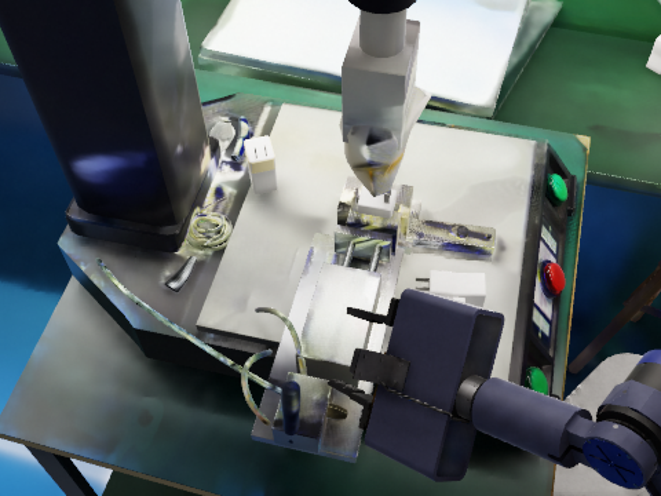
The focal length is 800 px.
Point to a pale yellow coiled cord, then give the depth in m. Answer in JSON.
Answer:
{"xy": [196, 241], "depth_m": 1.004}

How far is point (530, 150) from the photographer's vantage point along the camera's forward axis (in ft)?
3.553

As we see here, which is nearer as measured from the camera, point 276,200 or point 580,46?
point 276,200

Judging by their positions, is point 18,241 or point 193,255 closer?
point 193,255

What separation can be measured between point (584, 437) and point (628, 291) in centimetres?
159.9

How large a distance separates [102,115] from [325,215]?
1.025 ft

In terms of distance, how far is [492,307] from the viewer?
36.89 inches

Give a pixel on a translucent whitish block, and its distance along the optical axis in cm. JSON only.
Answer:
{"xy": [379, 59], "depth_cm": 74.9}

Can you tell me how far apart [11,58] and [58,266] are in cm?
79.9

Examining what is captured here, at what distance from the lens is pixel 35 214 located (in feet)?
7.427

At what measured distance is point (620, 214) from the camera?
2222 mm

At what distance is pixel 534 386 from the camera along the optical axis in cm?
91.6

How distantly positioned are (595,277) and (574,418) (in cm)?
158.6

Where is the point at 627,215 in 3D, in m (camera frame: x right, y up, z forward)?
(0.819, 0.089, 2.219)

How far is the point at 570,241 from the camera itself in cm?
110.6

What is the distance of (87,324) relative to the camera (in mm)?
1041

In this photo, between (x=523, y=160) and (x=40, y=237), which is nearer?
(x=523, y=160)

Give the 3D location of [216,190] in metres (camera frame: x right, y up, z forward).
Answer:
(-0.153, 0.077, 1.068)

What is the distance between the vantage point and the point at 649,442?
22.25 inches
